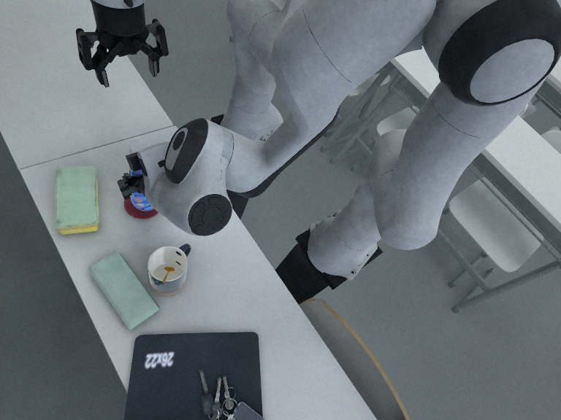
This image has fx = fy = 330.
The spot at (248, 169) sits 0.53 metres from the camera.
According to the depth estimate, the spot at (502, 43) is 0.28 metres from the camera.
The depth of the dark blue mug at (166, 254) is 0.72 metres.
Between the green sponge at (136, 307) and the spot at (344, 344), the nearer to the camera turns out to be the green sponge at (136, 307).
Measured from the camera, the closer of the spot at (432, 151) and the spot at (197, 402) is the spot at (432, 151).
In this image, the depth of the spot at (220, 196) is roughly 0.48 metres.
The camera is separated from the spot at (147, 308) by 0.68 metres.
